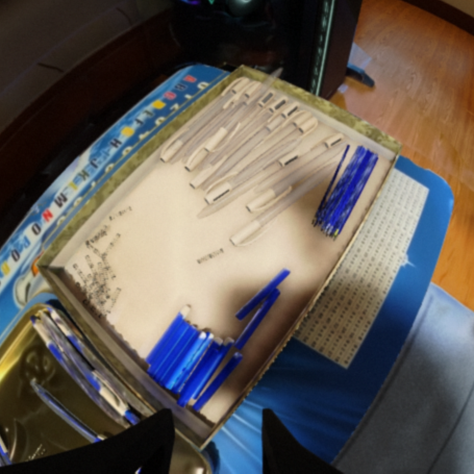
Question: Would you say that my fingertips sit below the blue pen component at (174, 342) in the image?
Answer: Yes.

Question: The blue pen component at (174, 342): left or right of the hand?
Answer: left

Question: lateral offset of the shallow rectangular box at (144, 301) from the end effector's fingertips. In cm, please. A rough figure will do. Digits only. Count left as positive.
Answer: +8

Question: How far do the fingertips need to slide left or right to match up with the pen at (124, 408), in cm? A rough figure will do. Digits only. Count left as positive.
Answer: +8

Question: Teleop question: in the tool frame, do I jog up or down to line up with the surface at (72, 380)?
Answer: down

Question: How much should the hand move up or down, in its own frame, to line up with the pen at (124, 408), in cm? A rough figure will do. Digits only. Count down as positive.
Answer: +7

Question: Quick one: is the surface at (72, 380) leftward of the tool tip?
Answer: Yes.

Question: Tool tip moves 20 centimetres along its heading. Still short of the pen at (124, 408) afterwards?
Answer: No.

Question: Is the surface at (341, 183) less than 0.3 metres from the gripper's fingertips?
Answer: Yes.

